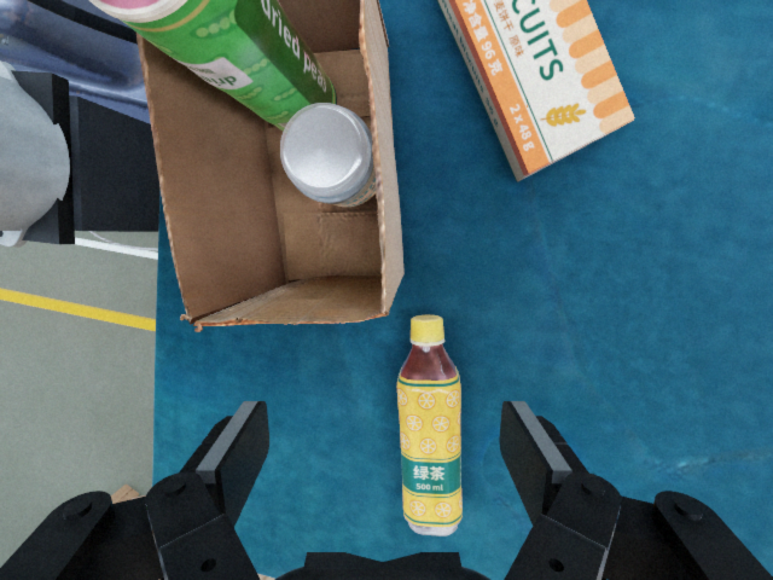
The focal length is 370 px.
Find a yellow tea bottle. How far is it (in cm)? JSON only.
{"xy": [435, 512], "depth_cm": 33.7}
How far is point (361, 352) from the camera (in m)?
0.385
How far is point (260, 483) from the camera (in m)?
0.425
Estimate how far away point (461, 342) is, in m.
0.369
